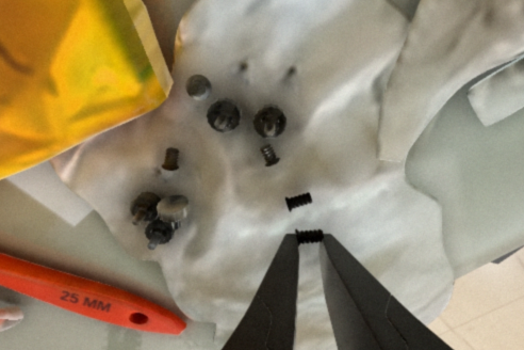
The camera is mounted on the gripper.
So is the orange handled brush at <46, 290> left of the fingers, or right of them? Pretty sure it's left.
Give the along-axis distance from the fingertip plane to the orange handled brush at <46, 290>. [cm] 0.9 cm from the fingertips.
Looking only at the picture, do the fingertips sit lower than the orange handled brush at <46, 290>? No.
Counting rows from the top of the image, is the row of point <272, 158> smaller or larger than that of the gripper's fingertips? The row number is smaller for point <272, 158>.
